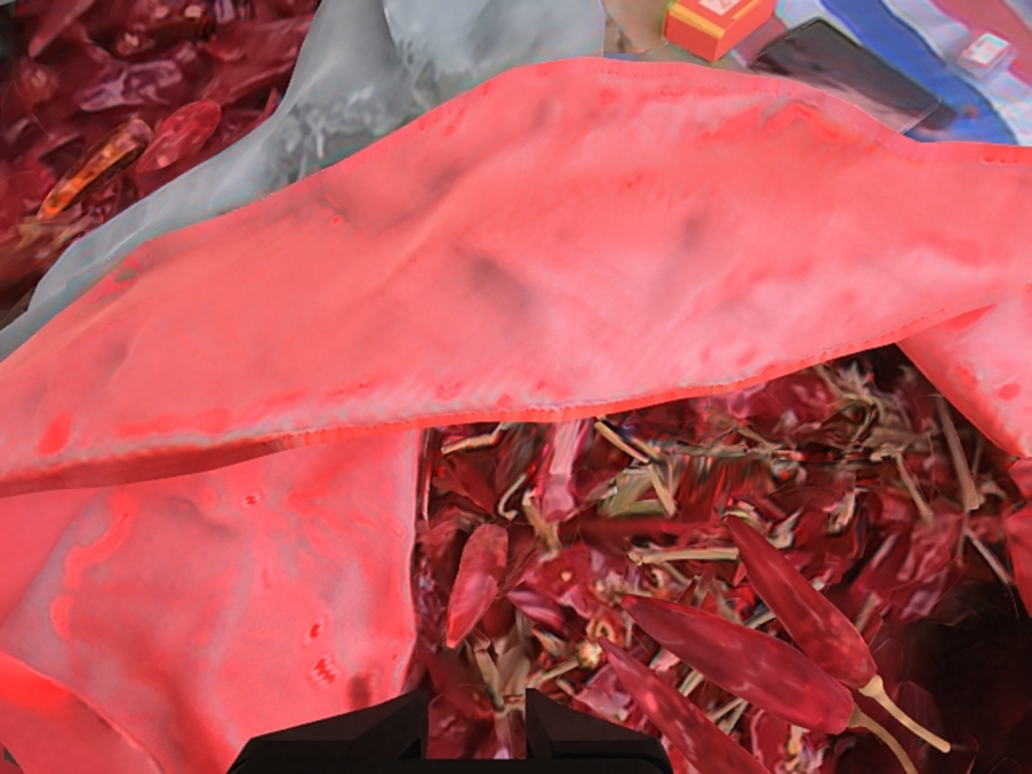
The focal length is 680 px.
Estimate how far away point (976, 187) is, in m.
0.215
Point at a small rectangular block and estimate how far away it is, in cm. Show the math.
Location: (997, 49)
Opposite edges: (967, 69), (998, 39)
Span in pixels = sqrt((998 - 967)^2 + (69 - 39)^2) = 43 px
True span: about 3.8 cm
Distance from the camera = focal length * true span / span in pixels = 680 * 3.8 / 43 = 60.1 cm
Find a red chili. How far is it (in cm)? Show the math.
Location: (707, 753)
Opposite edges: (661, 731), (688, 700)
Span in pixels = sqrt((688 - 661)^2 + (731 - 700)^2) = 41 px
True span: about 1.6 cm
Distance from the camera = focal length * true span / span in pixels = 680 * 1.6 / 41 = 26.5 cm
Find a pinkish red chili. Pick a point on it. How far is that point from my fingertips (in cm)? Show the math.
Where the fingertips would meet: at (476, 712), depth: about 18.5 cm
Pinkish red chili: at (462, 618), depth: about 27.6 cm
Ahead = object depth - fingertip depth = 27.6 - 18.5 = 9.1 cm
Right of the fingertips: about -1.1 cm
Down from the fingertips: about 0.5 cm
Distance = sqrt(ahead^2 + right^2 + down^2) = sqrt(9.1^2 + (-1.1)^2 + 0.5^2) = 9.2 cm
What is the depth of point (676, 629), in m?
0.280
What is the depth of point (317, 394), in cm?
15.8
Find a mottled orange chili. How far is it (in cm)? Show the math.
Location: (90, 168)
Opposite edges: (37, 219), (147, 125)
Span in pixels = sqrt((147 - 37)^2 + (219 - 125)^2) = 145 px
True span: about 9.1 cm
Distance from the camera = focal length * true span / span in pixels = 680 * 9.1 / 145 = 42.7 cm
